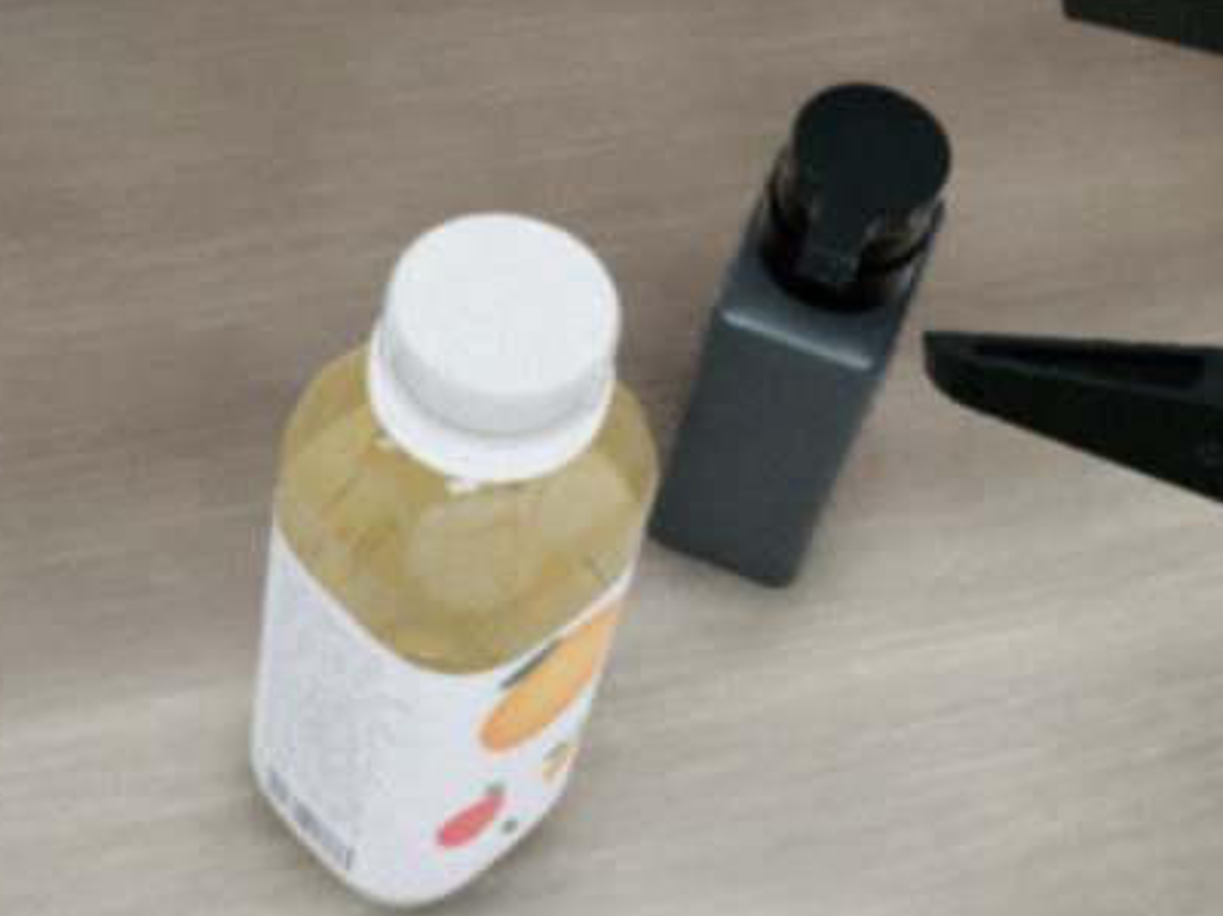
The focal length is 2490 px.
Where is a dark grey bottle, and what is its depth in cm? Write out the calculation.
Pixel: (724, 482)
Opposite edges: (699, 337), (876, 401)
Apparent span = √((876 − 699)² + (401 − 337)²) = 188 px
True span ≈ 4.1 cm
Distance = focal length × true span / apparent span = 2490 × 4.1 / 188 = 54.3 cm
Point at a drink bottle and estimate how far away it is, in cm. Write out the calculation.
Pixel: (363, 739)
Opposite edges: (267, 585), (603, 661)
Apparent span = √((603 − 267)² + (661 − 585)²) = 344 px
True span ≈ 6.7 cm
Distance = focal length × true span / apparent span = 2490 × 6.7 / 344 = 48.5 cm
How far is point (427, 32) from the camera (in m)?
0.688
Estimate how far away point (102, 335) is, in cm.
60.4
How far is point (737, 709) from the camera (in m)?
0.587
